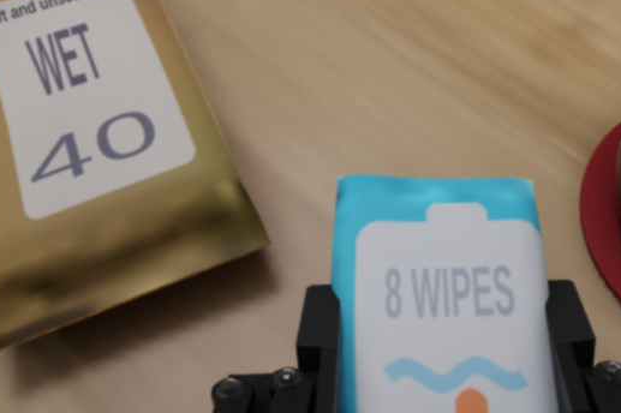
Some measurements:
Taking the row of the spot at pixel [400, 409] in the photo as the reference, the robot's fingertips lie above it.
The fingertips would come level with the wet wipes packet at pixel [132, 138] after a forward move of 67 millimetres.
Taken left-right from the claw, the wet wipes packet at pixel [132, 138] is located 81 millimetres to the left.
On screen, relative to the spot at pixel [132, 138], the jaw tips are lower.
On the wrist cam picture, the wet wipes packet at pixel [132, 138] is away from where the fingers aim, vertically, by 9 millimetres up.
